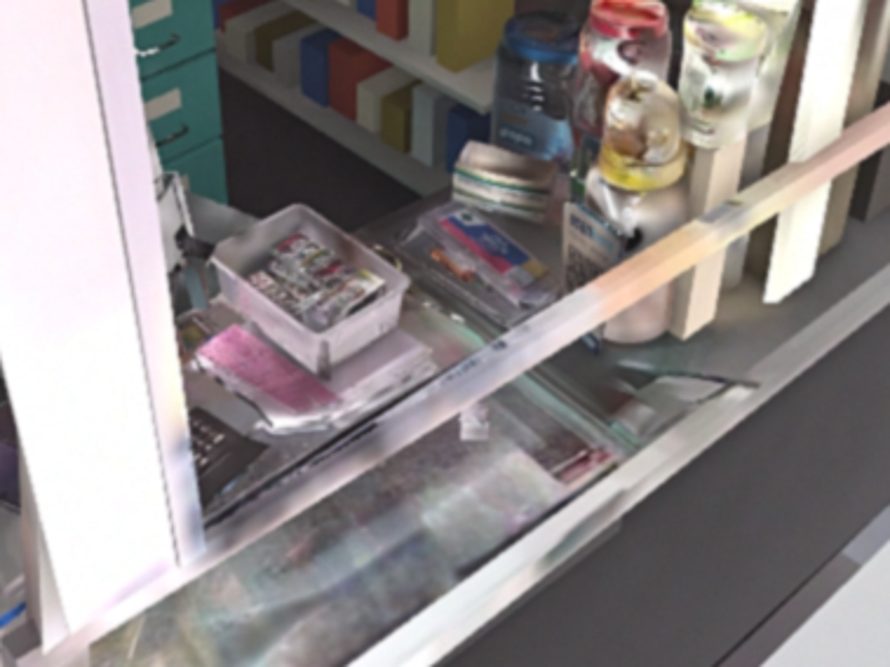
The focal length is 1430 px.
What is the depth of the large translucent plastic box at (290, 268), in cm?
194.5
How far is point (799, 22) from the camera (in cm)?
173.0
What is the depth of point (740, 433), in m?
1.939
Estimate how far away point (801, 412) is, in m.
2.064
